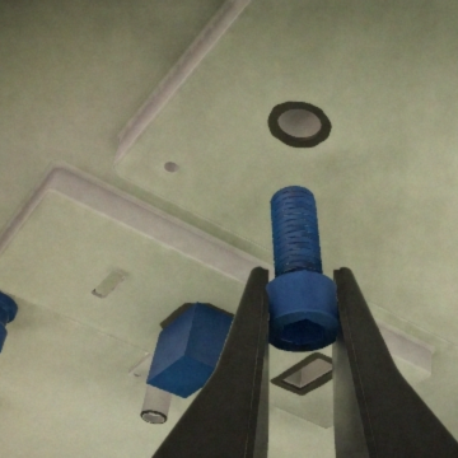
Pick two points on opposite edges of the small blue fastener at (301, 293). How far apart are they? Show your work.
Real span ≈ 3.0 cm
Edge pixels: (296, 186), (304, 352)
Span in pixels = √((304 − 296)² + (352 − 186)²) = 166 px
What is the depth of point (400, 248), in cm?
20.2
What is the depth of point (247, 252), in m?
0.224
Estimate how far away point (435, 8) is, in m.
0.149
